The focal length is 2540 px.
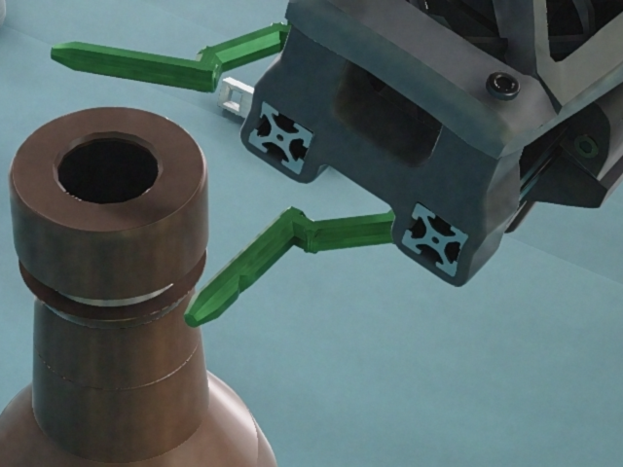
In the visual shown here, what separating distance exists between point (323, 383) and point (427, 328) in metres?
0.039

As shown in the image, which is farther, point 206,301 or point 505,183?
point 206,301

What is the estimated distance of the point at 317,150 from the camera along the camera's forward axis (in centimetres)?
40.2

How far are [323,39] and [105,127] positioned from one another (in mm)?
187

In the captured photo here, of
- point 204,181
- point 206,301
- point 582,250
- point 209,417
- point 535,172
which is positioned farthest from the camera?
point 582,250

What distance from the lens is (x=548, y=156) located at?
419 mm

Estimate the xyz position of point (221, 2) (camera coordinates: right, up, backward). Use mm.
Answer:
(-31, 80, -883)

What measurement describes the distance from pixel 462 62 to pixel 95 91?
472mm

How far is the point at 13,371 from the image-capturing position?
750 mm

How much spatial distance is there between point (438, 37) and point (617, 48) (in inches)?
1.09

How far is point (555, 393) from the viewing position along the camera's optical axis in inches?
29.35

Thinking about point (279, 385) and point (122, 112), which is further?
point (279, 385)

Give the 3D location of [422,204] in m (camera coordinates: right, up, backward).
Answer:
(0.017, 0.004, -0.396)

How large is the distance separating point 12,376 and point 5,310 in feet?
0.091

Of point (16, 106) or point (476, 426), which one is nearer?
point (476, 426)

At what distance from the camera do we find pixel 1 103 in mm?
840

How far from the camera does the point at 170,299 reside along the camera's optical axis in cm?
56.6

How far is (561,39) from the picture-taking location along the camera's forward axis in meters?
0.396

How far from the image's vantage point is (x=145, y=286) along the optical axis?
0.555m

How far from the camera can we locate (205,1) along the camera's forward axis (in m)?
0.883

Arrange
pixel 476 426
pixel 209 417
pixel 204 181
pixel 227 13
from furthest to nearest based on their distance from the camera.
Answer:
pixel 227 13 → pixel 476 426 → pixel 209 417 → pixel 204 181

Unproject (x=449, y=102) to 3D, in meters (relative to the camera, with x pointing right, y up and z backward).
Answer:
(0.021, 0.020, -0.380)
